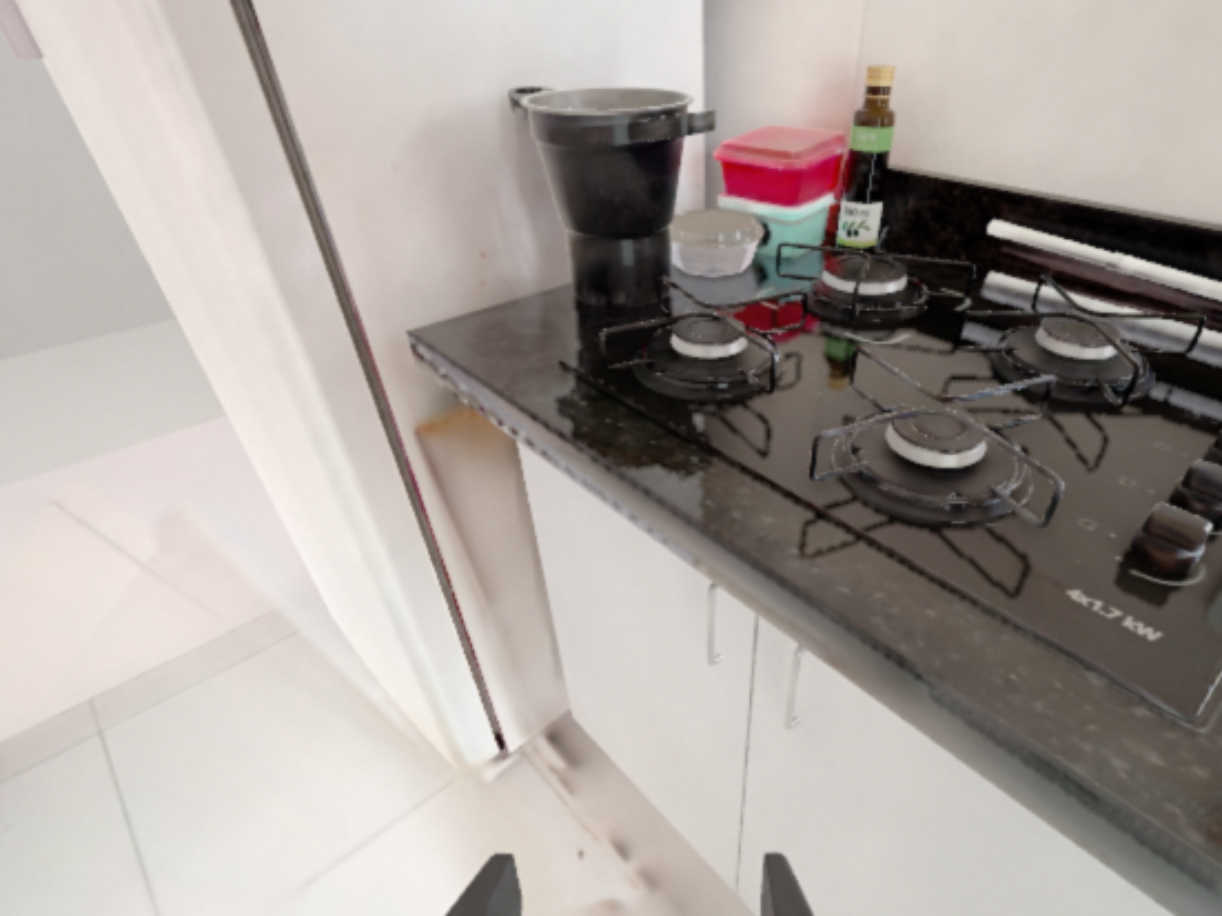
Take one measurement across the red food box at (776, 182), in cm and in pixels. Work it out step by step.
True size ~ 14.9 cm
Opposite edges: (725, 186), (837, 178)
Size in pixels = sqrt((837 - 725)**2 + (186 - 178)**2) = 112 px
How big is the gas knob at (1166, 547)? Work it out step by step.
True size ~ 3.9 cm
Opposite edges: (1155, 569), (1185, 510)
Size in pixels = sqrt((1185 - 1155)**2 + (569 - 510)**2) = 66 px
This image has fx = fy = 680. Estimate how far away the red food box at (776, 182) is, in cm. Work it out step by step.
Distance = focal length * true size / size in pixels = 680 * 14.9 / 112 = 90.5 cm
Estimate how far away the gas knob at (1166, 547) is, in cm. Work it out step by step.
Distance = focal length * true size / size in pixels = 680 * 3.9 / 66 = 40.2 cm
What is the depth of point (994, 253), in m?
0.811
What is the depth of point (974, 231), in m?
0.817
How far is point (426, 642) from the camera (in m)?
1.038
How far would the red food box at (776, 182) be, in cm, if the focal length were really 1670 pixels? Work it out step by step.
Distance = focal length * true size / size in pixels = 1670 * 14.9 / 112 = 222.2 cm
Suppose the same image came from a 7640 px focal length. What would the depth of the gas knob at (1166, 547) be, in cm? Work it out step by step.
Distance = focal length * true size / size in pixels = 7640 * 3.9 / 66 = 451.5 cm
